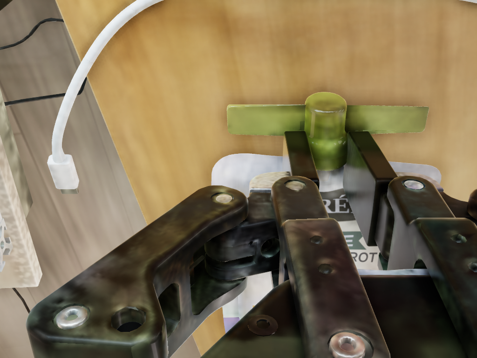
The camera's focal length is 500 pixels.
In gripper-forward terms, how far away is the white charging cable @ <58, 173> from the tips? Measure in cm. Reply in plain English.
Approximately 1.5 cm.
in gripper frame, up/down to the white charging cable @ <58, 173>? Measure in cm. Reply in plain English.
Go 1.3 cm down.
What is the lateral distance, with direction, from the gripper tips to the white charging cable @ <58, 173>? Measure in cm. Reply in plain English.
Just about 9.7 cm to the left.
